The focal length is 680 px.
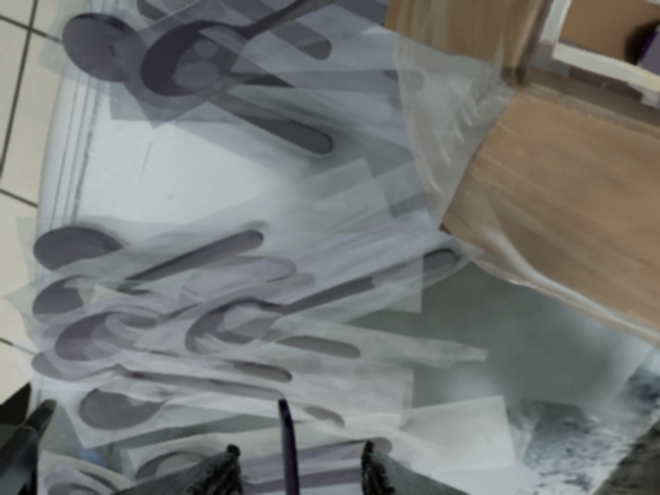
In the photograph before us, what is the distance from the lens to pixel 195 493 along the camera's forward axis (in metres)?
0.14

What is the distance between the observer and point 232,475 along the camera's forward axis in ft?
0.60

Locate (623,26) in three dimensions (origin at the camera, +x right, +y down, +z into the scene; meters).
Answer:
(0.132, -0.099, 0.305)

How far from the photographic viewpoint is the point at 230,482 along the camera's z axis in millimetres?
180

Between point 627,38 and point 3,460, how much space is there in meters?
0.30

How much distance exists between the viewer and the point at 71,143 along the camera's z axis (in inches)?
15.89

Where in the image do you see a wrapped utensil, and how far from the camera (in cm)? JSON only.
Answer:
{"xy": [489, 429], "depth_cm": 37.8}

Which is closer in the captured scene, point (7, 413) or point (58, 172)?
point (58, 172)

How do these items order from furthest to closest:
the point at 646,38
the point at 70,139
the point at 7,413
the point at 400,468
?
the point at 7,413
the point at 70,139
the point at 646,38
the point at 400,468

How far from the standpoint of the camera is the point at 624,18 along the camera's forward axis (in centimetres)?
30.4

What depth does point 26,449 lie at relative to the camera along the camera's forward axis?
0.660 feet

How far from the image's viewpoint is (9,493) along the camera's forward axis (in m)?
0.19

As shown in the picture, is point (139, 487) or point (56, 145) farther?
point (56, 145)

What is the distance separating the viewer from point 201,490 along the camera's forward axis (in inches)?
5.74

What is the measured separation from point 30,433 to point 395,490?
0.396 ft

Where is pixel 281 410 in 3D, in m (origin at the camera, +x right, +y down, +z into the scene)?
(-0.014, 0.047, 0.195)

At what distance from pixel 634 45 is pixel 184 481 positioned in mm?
271
